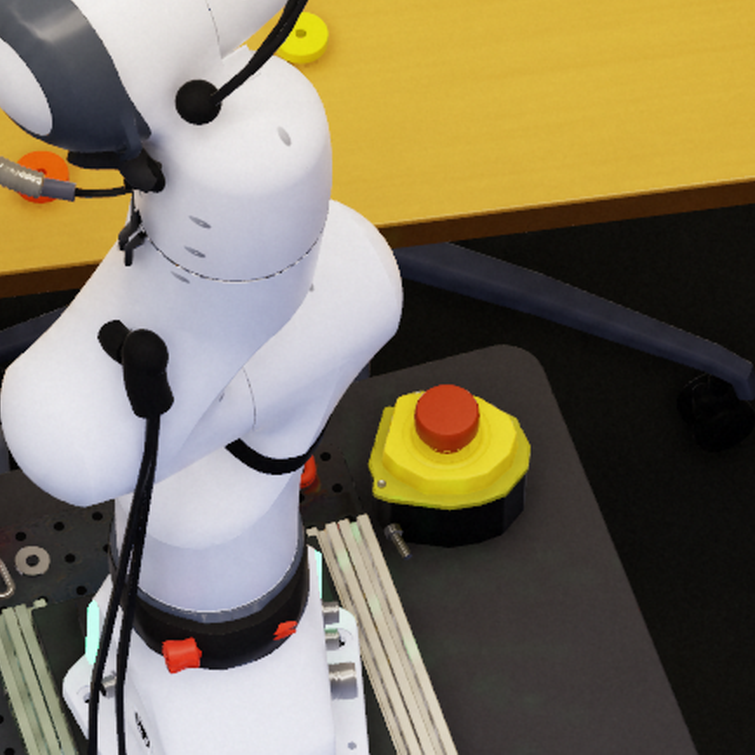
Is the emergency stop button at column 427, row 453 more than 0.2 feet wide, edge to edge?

Yep

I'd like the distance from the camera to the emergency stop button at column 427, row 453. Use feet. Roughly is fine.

15 feet

